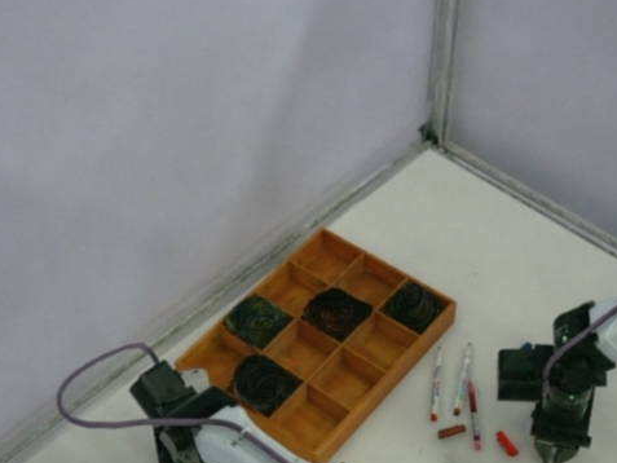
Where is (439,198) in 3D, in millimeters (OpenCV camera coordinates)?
(223, -56, 1994)

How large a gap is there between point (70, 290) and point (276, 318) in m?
0.323

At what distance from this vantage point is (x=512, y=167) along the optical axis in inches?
81.60

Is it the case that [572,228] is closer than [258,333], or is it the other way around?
[258,333]

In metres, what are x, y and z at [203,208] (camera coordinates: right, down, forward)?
(-0.154, -0.033, 1.724)

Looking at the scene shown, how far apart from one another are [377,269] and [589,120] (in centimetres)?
42.3

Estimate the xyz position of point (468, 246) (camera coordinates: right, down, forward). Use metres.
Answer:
(0.264, 0.024, 1.915)

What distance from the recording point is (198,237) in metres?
1.751

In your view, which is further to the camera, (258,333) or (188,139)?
(258,333)

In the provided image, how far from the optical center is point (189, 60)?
1.530 m

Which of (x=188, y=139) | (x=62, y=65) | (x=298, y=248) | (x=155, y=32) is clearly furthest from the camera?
(x=298, y=248)

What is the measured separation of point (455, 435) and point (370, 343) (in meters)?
0.200

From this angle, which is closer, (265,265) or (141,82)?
(141,82)

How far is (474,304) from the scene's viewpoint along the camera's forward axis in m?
1.828

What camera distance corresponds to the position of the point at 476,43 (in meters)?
1.968

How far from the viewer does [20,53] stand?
1.306m

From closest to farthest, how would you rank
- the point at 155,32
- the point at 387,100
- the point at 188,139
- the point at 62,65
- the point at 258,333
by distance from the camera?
the point at 62,65
the point at 155,32
the point at 188,139
the point at 258,333
the point at 387,100

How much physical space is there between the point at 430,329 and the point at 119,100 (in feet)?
1.904

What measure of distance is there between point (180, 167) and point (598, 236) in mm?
772

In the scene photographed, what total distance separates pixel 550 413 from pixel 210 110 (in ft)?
2.019

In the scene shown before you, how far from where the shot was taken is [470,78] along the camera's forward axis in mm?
2025

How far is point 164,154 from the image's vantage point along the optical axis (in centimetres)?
159.0

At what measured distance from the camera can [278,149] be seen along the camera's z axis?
5.889 ft
